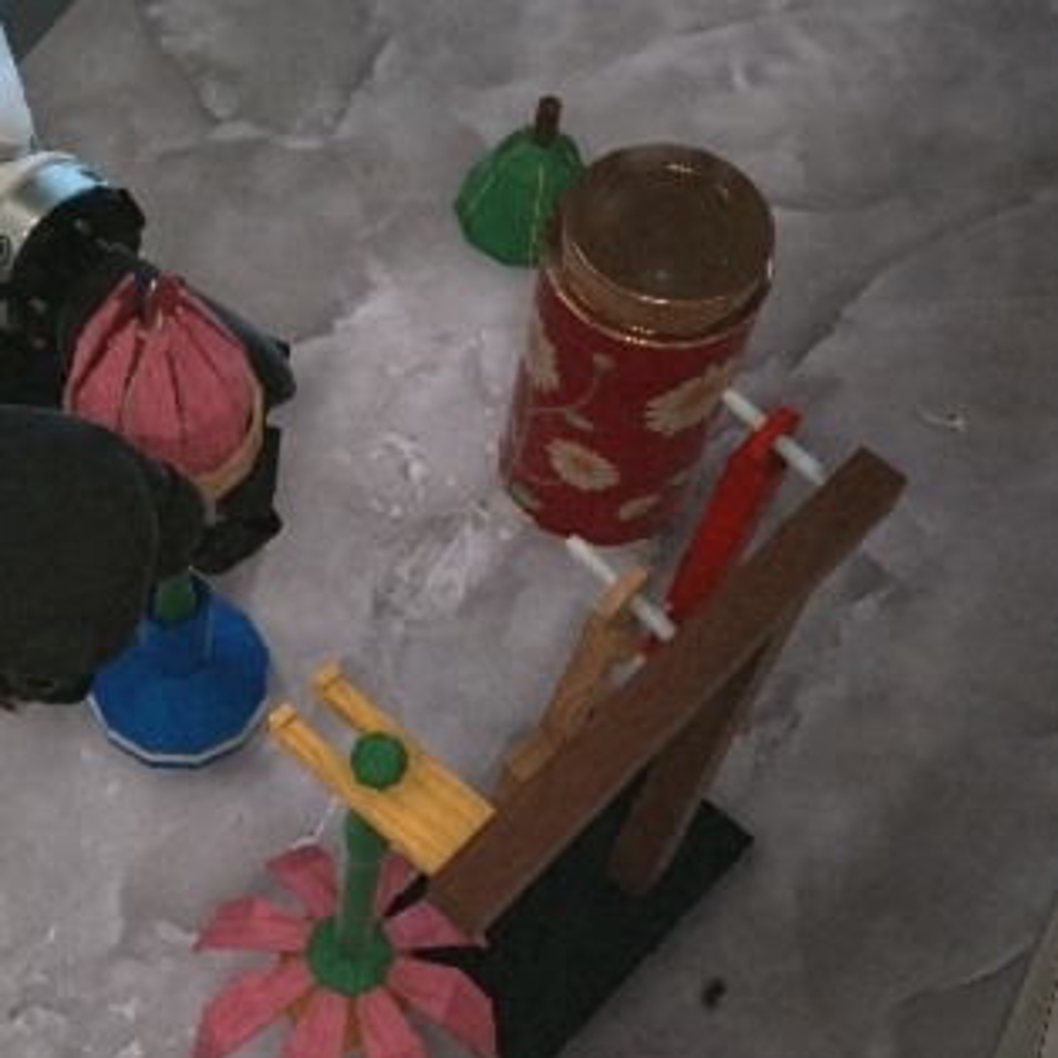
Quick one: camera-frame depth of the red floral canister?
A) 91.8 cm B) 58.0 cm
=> A)
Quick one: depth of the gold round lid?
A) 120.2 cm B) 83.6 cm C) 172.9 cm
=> B)
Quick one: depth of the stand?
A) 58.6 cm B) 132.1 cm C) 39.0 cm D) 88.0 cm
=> D)
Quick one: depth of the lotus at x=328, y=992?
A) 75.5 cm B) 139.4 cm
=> A)
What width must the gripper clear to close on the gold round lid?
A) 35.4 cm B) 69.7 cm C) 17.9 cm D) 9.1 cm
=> D)
